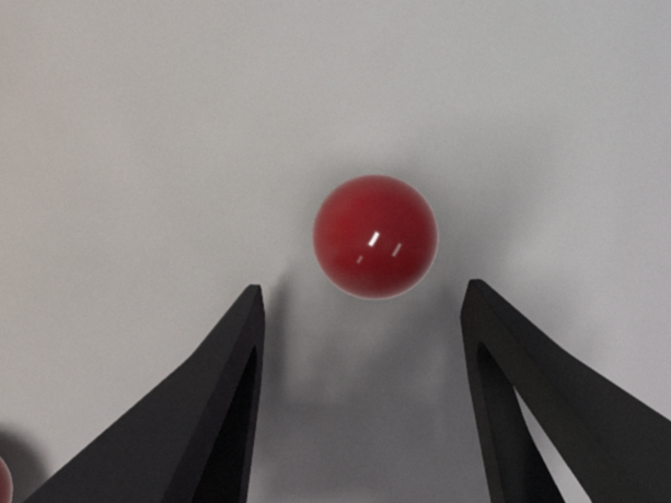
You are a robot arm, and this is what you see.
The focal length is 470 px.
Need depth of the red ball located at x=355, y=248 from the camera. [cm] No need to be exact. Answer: 12 centimetres
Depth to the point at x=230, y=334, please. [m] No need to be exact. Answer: 0.09 metres
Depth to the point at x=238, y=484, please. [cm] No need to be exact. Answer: 10 centimetres
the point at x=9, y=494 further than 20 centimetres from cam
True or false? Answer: false
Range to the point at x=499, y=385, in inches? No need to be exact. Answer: 4 inches
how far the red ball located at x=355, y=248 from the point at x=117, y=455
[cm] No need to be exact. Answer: 7 centimetres
